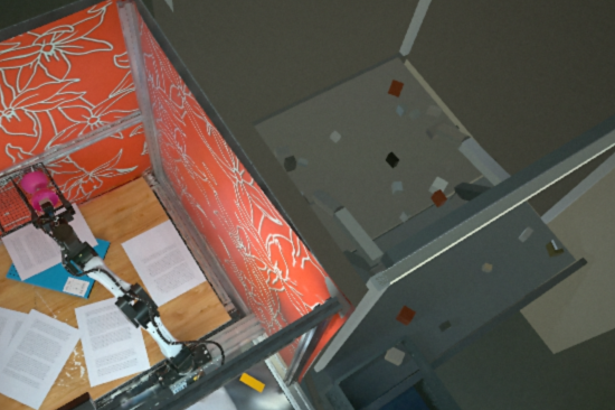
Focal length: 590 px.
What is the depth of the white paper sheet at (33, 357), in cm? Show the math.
True size ≈ 21.0 cm
Opposite edges: (9, 344), (59, 373)
Size in pixels = √((59 − 9)² + (373 − 344)²) = 58 px
Distance = focal length × true size ÷ size in pixels = 590 × 21.0 ÷ 58 = 213.6 cm
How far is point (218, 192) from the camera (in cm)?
175.7
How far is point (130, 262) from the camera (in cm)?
225.2
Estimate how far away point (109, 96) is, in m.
1.92
